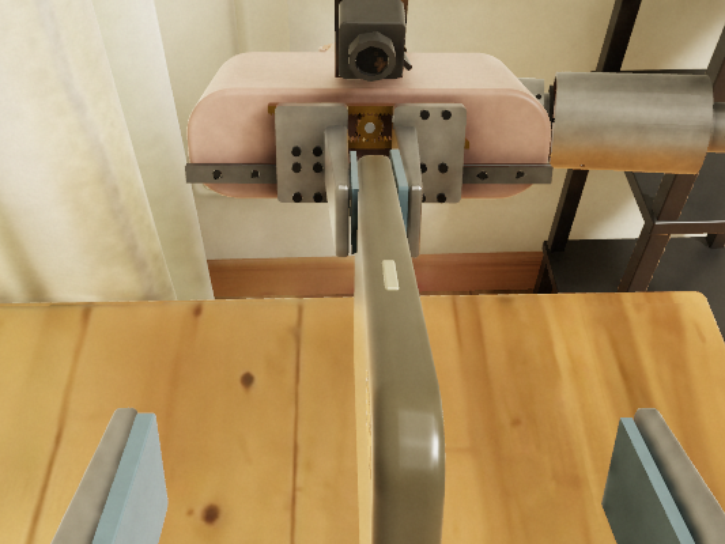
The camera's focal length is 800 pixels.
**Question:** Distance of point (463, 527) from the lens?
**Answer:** Somewhere near 467 mm.

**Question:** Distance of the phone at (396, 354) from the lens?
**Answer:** Somewhere near 137 mm.

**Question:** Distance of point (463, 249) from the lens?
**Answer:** Somewhere near 1262 mm.

